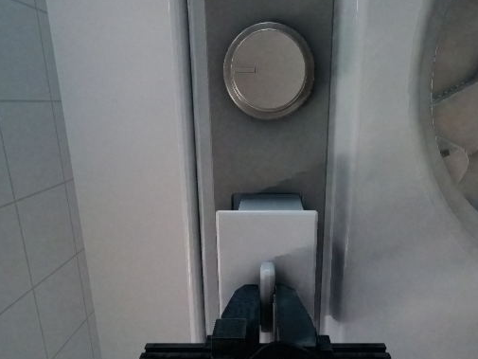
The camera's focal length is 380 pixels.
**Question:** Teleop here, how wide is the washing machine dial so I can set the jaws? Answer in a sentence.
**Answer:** That'd be about 4.9 cm.

